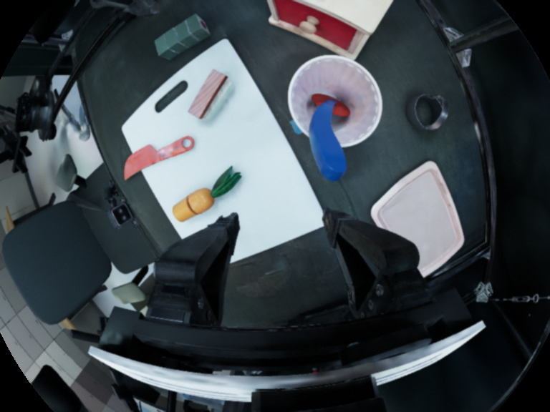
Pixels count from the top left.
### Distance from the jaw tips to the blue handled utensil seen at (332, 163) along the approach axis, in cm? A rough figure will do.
Around 3 centimetres.

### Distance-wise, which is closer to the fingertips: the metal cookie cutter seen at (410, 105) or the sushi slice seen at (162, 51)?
The metal cookie cutter.

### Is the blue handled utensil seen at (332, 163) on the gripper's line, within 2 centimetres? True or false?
False.

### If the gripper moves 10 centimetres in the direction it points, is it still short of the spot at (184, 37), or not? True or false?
True.

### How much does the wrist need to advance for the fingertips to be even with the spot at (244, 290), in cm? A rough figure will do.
Around 13 centimetres.

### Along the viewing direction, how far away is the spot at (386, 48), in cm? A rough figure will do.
Around 23 centimetres.

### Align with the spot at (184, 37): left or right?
Left.

